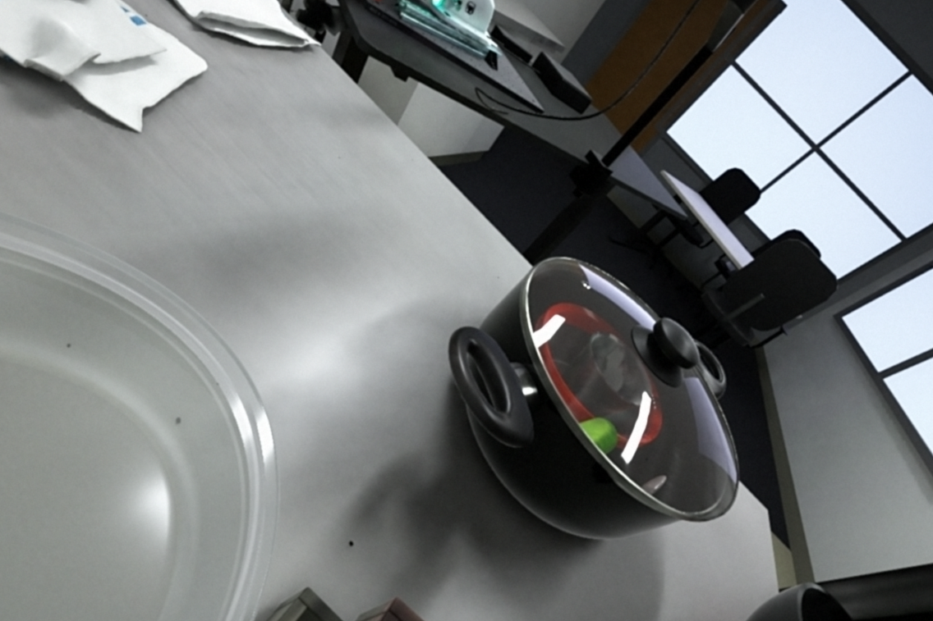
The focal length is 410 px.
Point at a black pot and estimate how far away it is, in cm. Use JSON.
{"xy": [526, 407], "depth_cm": 24.7}
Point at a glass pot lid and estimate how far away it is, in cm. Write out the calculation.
Pixel: (614, 344)
Edges: (547, 258), (720, 516)
Span in pixels = √((720 − 547)² + (516 − 258)²) = 311 px
Real span ≈ 24.0 cm
Distance = focal length × real span / span in pixels = 410 × 24.0 / 311 = 31.6 cm
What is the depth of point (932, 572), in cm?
45.0
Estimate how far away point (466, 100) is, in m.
0.740
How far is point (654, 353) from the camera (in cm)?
31.9
